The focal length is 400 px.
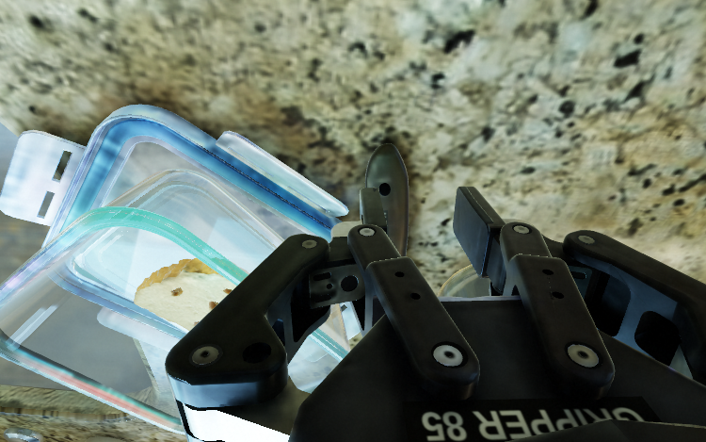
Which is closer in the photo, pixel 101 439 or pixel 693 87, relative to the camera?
pixel 693 87

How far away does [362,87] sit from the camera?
0.622 ft

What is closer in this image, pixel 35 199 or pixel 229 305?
pixel 229 305

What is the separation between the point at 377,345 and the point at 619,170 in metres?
0.19

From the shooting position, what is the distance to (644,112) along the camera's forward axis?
0.632ft

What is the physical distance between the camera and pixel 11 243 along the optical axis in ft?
1.97

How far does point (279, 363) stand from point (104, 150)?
0.18 metres

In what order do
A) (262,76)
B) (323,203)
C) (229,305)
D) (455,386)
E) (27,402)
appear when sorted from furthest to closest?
(27,402), (323,203), (262,76), (229,305), (455,386)

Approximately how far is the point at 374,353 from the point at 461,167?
15.3 centimetres

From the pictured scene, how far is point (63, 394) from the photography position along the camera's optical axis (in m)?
0.45

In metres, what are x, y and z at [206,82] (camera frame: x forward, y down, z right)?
(0.191, -0.065, -0.069)

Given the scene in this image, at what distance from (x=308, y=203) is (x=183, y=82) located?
86mm

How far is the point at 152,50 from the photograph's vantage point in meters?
0.18

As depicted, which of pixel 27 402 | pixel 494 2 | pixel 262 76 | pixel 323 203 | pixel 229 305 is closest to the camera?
pixel 229 305

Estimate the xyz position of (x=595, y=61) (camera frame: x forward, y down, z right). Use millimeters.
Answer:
(178, -70, 107)

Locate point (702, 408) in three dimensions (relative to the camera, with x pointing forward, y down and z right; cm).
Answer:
(7.3, 3.4, 6.3)

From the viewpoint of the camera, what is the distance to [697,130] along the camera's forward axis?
7.78 inches

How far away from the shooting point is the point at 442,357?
0.07 m

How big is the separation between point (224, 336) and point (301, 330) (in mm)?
37

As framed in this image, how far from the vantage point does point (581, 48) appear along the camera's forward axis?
175mm

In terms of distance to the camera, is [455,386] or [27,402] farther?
[27,402]

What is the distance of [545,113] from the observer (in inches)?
7.66

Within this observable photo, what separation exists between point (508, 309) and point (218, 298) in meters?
0.20
